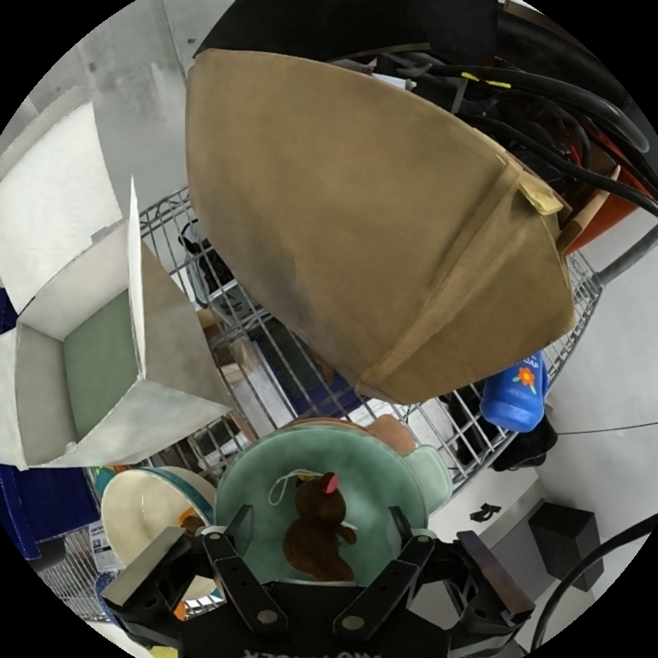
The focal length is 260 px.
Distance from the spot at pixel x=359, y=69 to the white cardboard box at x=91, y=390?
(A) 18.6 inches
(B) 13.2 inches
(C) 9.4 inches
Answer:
B
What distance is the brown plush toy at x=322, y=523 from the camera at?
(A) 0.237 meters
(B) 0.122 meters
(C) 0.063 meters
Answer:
B
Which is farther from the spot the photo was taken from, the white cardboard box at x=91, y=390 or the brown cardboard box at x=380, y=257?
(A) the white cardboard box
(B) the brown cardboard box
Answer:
A
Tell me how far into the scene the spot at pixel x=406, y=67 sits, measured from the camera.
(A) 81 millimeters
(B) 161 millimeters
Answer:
A
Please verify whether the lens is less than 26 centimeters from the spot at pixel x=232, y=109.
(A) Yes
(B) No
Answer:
A
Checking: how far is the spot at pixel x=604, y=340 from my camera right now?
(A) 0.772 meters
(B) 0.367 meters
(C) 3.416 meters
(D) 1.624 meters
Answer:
B
